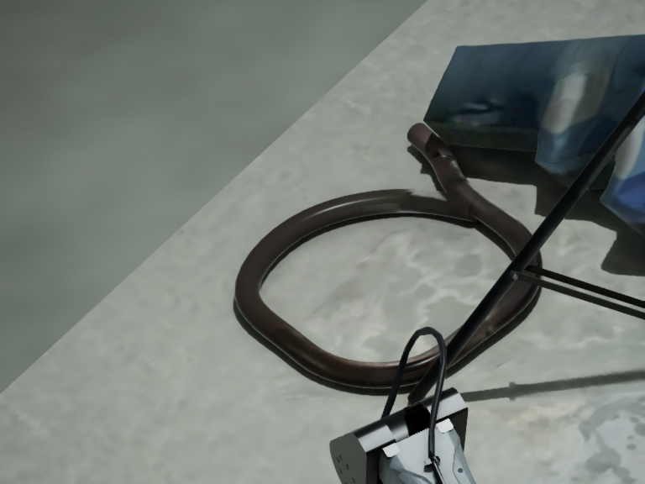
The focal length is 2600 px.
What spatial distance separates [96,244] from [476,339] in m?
0.504

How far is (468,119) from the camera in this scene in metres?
2.873

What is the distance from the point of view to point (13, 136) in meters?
3.148

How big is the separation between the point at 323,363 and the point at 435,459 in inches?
27.73

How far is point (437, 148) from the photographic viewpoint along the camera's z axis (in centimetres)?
293.8

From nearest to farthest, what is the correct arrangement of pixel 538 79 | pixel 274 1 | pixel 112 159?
pixel 538 79 → pixel 112 159 → pixel 274 1

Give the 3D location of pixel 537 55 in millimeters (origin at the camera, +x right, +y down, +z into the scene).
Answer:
(238, -207, 2871)

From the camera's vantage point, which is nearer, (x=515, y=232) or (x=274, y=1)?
(x=515, y=232)

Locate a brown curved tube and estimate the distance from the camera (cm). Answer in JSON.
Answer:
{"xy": [451, 176], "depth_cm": 289.3}

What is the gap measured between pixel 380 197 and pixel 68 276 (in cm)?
36.3

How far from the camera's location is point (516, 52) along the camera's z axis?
113.91 inches

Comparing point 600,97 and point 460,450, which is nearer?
point 460,450

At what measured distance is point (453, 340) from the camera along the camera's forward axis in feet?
8.561

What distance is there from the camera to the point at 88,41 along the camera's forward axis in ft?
10.759

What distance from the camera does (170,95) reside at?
3.161 metres

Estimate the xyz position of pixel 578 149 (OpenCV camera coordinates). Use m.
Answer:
(0.274, -0.098, 2.779)

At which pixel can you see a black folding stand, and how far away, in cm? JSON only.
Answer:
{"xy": [512, 268], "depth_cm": 254.2}

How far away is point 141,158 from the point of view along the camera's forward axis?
3.072 m

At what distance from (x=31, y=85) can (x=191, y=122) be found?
240 millimetres
